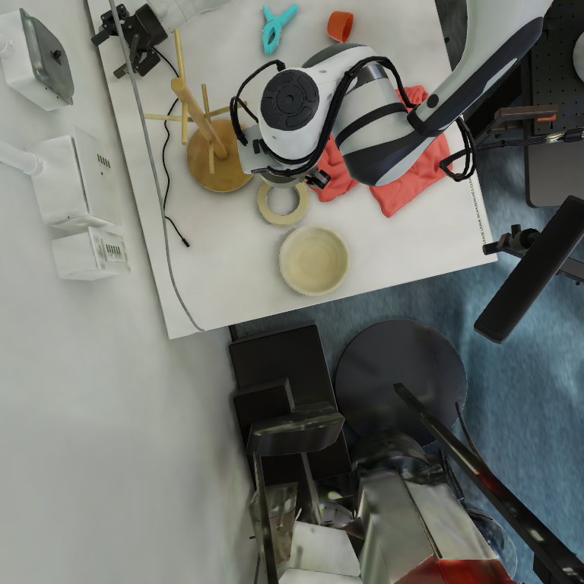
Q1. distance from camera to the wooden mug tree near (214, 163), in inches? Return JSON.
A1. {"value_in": 38.6}

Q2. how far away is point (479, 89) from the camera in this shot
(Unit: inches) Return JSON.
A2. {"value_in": 18.6}

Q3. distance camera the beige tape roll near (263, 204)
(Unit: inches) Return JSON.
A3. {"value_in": 38.0}

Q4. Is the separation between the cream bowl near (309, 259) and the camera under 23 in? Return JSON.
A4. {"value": false}

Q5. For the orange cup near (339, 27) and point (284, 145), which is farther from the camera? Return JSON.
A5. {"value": "orange cup near (339, 27)"}

